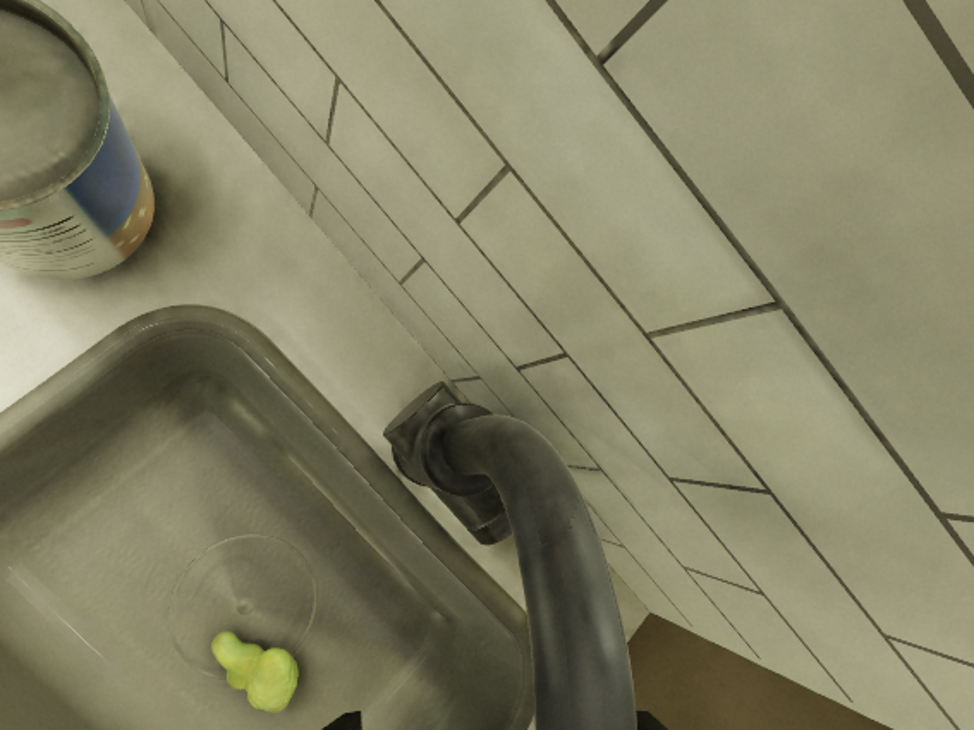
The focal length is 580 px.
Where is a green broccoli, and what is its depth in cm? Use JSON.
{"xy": [265, 669], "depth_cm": 26.0}
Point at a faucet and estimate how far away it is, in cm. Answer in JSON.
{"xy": [579, 727], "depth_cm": 10.6}
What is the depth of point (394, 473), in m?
0.254
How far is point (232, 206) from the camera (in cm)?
24.7
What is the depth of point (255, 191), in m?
0.251
